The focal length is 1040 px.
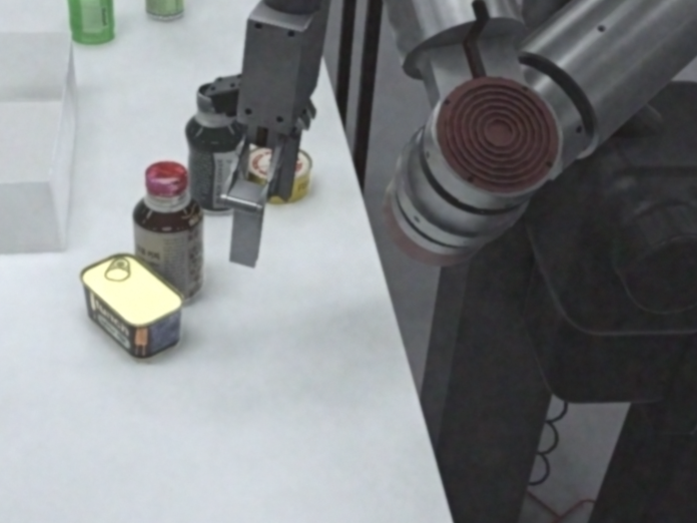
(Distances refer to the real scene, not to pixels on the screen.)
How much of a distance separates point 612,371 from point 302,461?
0.558m

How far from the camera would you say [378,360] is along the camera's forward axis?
3.106 ft

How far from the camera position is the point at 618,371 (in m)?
1.276

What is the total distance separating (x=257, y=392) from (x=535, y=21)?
583mm

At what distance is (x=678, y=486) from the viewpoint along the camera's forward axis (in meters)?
1.445

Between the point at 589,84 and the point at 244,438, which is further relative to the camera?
the point at 244,438

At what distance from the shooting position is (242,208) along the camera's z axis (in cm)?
73.6

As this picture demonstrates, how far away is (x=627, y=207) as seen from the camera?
1081mm

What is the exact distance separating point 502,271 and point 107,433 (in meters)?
0.672

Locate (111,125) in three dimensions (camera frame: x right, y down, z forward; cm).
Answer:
(-28.4, -16.3, 123.9)

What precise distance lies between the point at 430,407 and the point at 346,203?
0.586m

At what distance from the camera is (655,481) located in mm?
1454

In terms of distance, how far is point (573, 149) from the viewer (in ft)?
2.102

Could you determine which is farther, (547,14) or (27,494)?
(547,14)

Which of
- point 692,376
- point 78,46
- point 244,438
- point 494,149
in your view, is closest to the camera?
point 494,149

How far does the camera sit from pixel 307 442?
86.1 cm

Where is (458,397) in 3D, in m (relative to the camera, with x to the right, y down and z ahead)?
(0.158, 0.195, 1.513)
